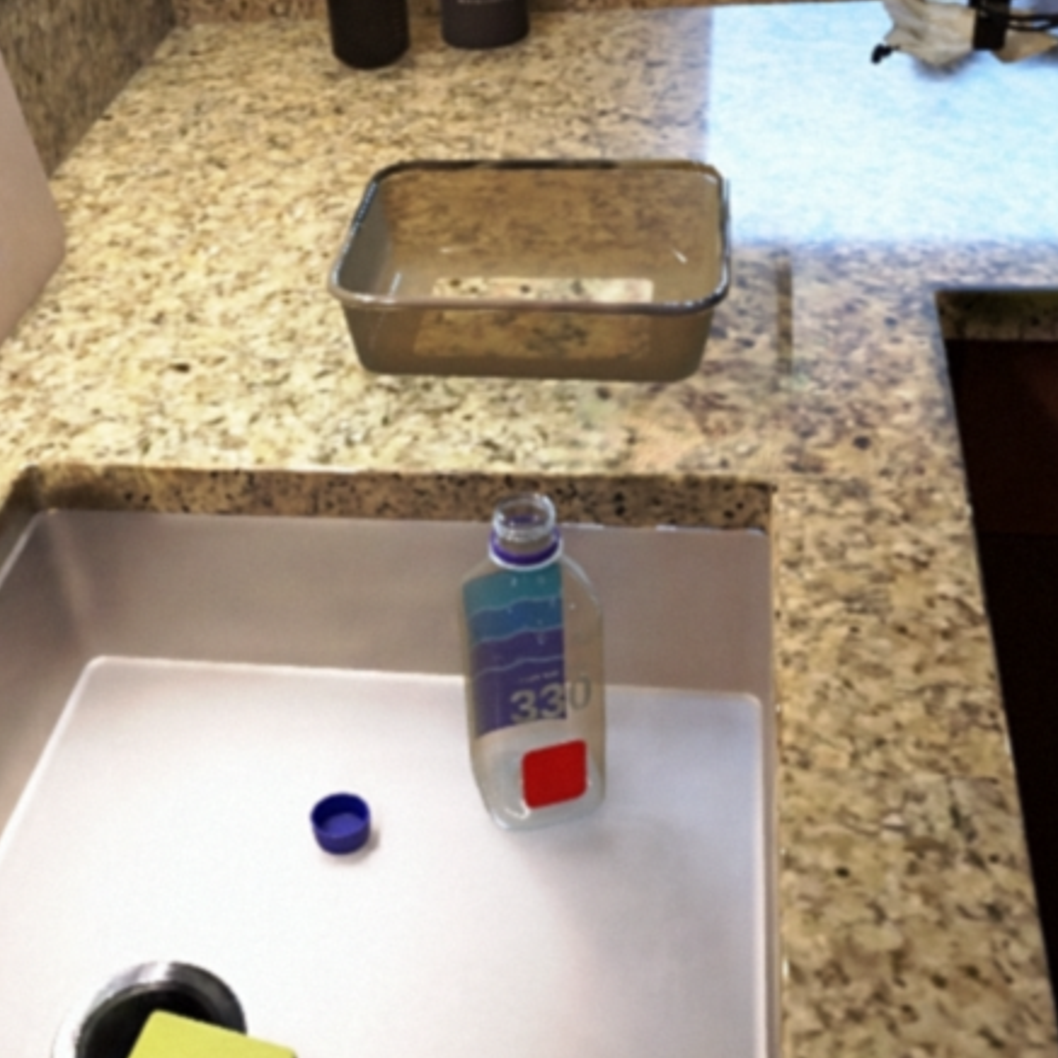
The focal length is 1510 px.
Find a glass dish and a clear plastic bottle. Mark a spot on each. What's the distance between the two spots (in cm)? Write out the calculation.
Glass dish: at (679, 228), depth ≈ 89.6 cm
Clear plastic bottle: at (538, 604), depth ≈ 66.9 cm
Difference across the image ≈ 24.0 cm
Depth difference = 89.6 - 66.9 = 22.7 cm
Straight-line distance = sqrt(difference across the image^2 + depth difference^2) = sqrt(24.0^2 + 22.7^2) = 33.0 cm
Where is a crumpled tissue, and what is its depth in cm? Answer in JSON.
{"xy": [926, 23], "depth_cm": 112.3}
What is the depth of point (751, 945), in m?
0.679
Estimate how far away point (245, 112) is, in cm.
116.5
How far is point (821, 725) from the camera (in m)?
0.591
